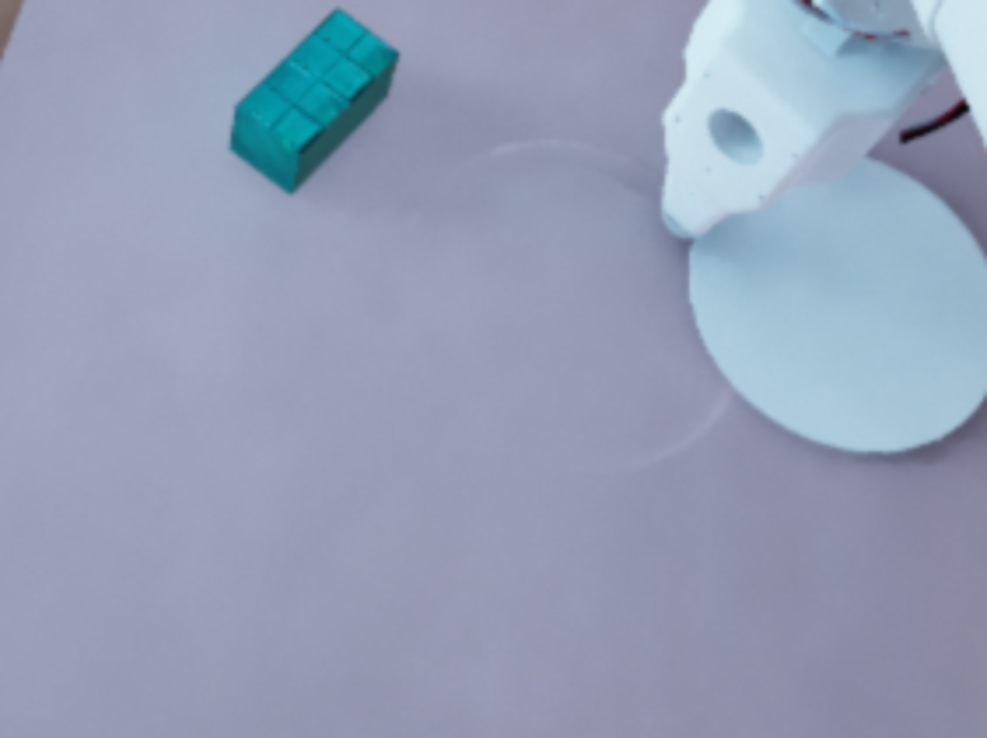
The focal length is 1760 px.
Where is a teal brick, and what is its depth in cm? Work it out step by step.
Location: (295, 145)
Edges: (251, 163), (375, 35)
Size in the image = sqrt((375 - 251)**2 + (163 - 35)**2) = 178 px
True size ~ 4.4 cm
Distance = focal length * true size / size in the image = 1760 * 4.4 / 178 = 43.5 cm
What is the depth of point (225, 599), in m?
0.393
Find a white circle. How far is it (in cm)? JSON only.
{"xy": [855, 355], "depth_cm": 46.1}
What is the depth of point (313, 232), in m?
0.436
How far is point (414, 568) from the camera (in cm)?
40.8
